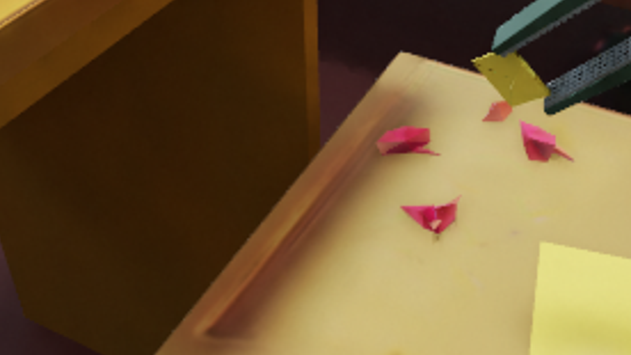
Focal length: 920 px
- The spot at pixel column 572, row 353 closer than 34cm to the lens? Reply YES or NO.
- NO
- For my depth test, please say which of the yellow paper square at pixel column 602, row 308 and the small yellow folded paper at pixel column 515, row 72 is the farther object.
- The yellow paper square
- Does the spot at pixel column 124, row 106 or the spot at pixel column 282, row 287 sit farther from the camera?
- The spot at pixel column 124, row 106
